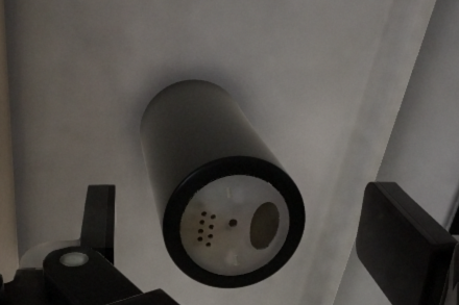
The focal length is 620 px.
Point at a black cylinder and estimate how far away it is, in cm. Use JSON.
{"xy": [221, 201], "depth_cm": 15.7}
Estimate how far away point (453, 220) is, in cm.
31.5
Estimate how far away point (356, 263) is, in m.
0.321
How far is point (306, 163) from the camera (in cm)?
25.1
